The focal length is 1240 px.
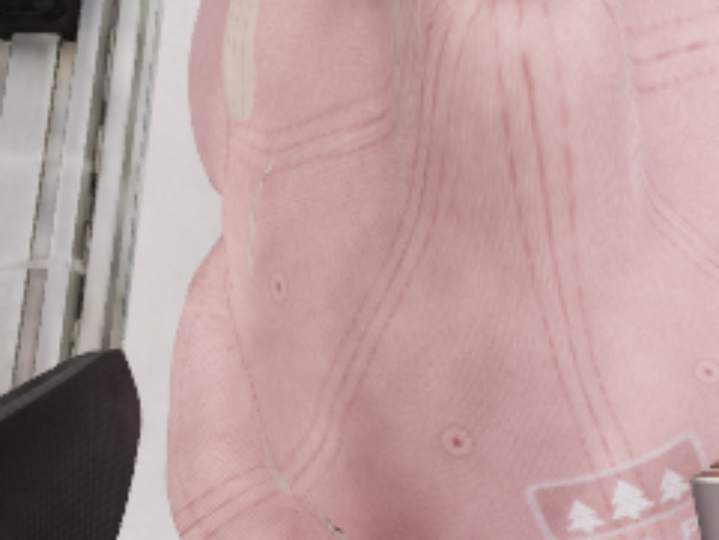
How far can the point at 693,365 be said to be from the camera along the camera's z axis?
0.685 feet

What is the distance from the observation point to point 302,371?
0.749ft

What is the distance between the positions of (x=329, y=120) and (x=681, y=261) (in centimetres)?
7.1

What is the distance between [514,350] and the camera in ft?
0.627

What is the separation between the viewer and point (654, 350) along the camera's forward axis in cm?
20.2

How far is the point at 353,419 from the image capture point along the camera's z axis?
0.218 m

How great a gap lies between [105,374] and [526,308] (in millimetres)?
67

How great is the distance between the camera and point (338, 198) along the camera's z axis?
225 millimetres

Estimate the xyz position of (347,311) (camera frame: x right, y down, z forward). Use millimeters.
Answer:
(-2, 7, 215)

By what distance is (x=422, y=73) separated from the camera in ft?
0.552

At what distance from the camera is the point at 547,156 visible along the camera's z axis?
0.160 m

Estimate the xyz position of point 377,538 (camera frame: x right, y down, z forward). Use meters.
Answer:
(0.004, 0.048, 0.225)

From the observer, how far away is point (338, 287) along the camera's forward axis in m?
0.219

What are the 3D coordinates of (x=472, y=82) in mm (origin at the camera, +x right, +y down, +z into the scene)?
(15, -24, 158)

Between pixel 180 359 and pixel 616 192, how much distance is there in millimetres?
111
